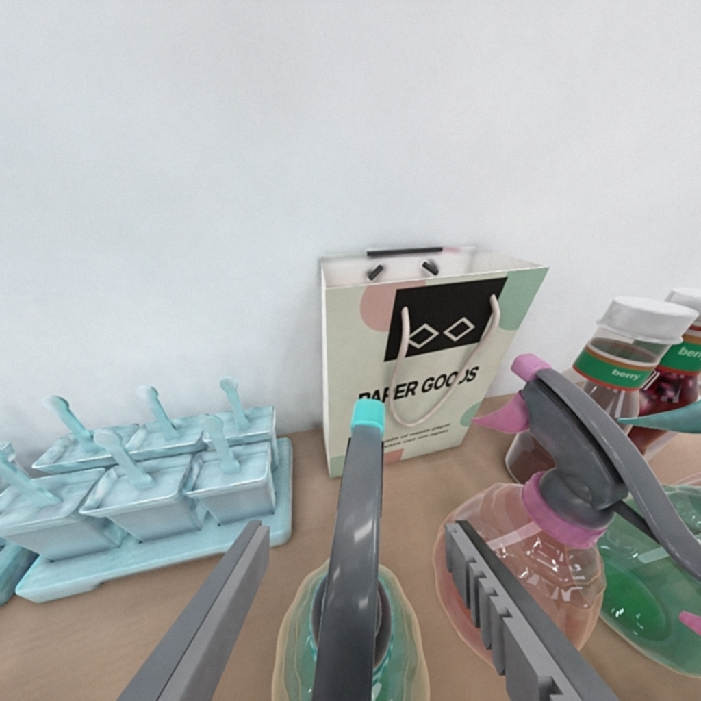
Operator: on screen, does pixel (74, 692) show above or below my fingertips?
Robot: below
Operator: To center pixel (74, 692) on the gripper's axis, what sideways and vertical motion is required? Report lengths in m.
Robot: 0.179 left, 0.154 down
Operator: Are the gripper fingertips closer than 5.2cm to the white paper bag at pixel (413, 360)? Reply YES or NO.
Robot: NO
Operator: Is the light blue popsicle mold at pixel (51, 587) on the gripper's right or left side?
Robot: left
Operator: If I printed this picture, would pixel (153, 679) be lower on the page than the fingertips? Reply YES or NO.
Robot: YES
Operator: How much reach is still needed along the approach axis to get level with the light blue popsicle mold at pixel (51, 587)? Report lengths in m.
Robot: 0.114
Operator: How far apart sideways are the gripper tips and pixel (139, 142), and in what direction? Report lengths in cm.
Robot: 14.6 left
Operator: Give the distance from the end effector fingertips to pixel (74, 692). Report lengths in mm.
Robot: 254
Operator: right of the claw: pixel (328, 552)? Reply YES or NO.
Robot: NO
